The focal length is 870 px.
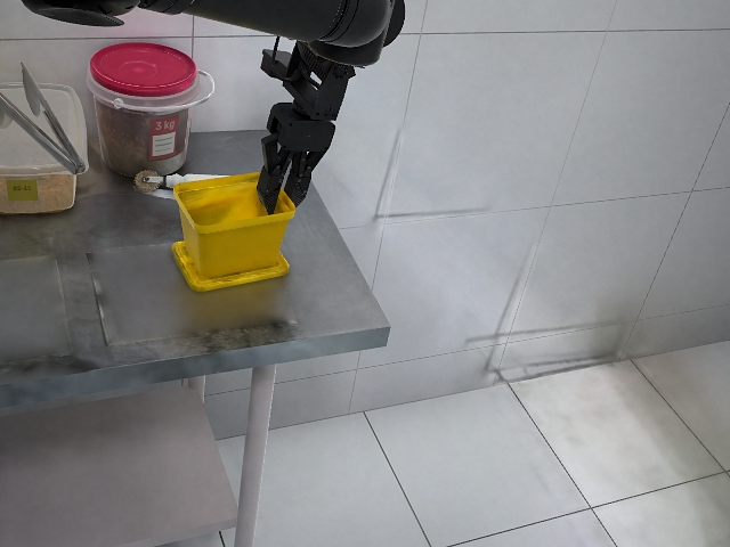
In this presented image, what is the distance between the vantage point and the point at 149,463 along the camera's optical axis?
1767 millimetres

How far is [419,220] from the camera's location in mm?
1983

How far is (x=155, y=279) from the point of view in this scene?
127.5cm

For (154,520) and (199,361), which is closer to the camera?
(199,361)

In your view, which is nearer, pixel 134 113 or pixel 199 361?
pixel 199 361

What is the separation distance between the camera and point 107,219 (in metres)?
1.372

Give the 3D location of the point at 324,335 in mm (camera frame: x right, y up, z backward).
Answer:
(-57, -88, -1236)

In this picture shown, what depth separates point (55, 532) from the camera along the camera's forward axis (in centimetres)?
161.1

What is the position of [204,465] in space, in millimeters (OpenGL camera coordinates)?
(-327, -392, -1783)

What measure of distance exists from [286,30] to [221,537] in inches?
57.38

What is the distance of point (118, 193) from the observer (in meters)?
1.432

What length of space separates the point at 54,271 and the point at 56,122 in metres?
0.229

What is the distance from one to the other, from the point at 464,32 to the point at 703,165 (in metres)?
0.873

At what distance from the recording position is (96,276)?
1.261m

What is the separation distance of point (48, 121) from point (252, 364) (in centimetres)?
49.8

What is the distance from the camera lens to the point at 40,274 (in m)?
1.246

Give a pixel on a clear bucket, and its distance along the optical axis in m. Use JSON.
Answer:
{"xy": [144, 123], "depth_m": 1.401}

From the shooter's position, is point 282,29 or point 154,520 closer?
point 282,29
